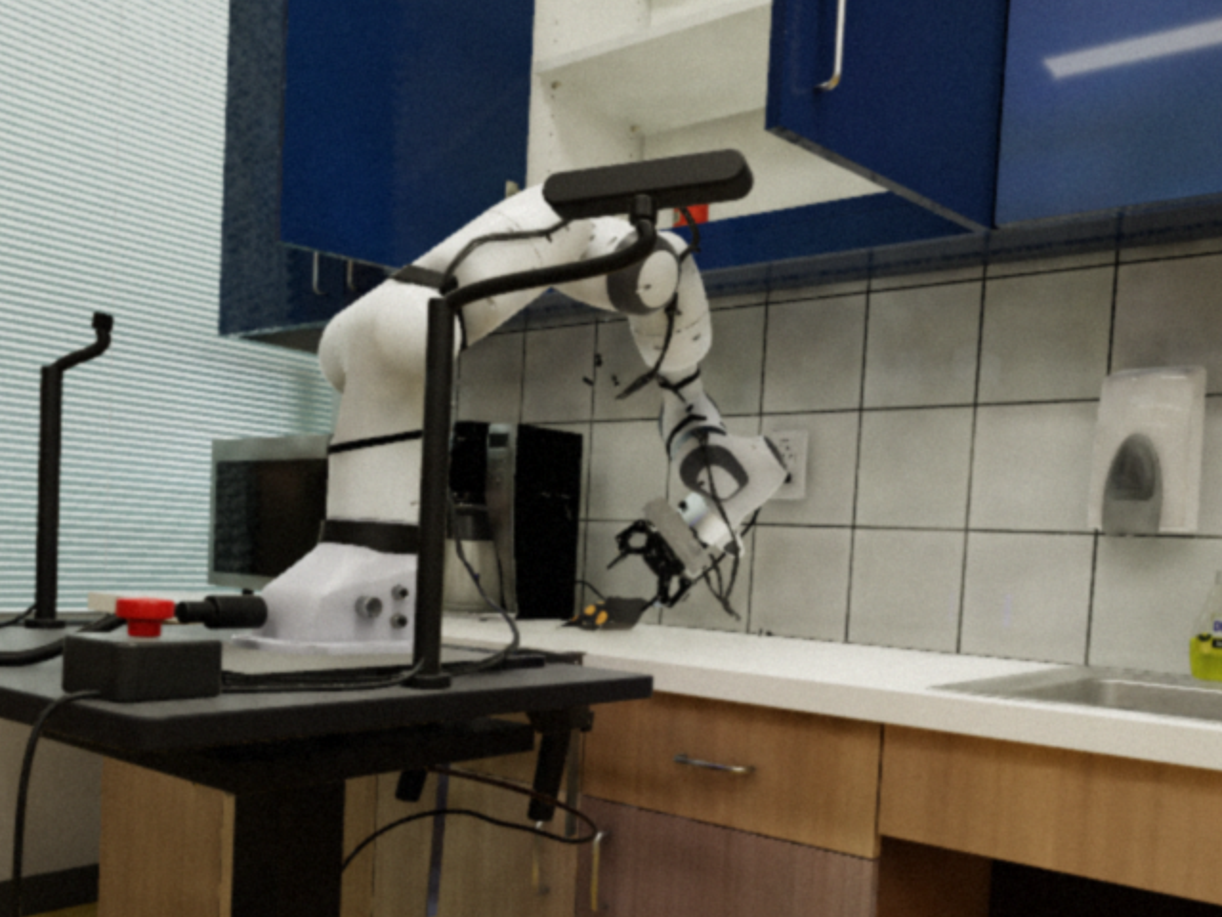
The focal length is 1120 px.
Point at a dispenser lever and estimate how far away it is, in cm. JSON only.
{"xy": [1140, 478], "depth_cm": 154.3}
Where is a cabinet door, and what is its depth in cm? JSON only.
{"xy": [898, 23], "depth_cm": 124.8}
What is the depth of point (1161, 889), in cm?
108.1
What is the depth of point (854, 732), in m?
1.278
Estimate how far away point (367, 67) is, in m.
1.716
